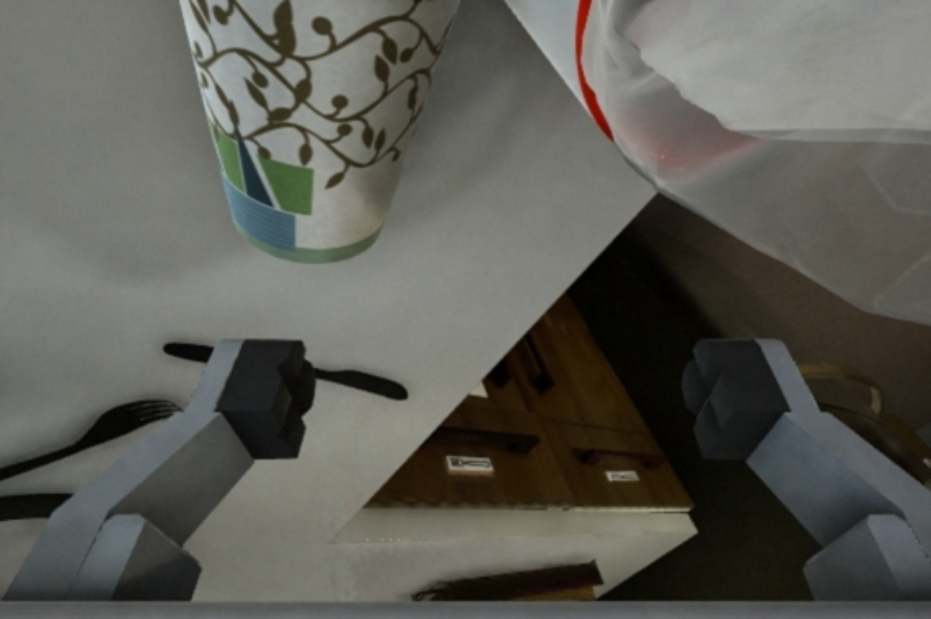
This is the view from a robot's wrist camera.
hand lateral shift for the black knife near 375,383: 7.7 cm left
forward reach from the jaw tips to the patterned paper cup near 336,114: 6.9 cm
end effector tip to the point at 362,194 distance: 9.3 cm
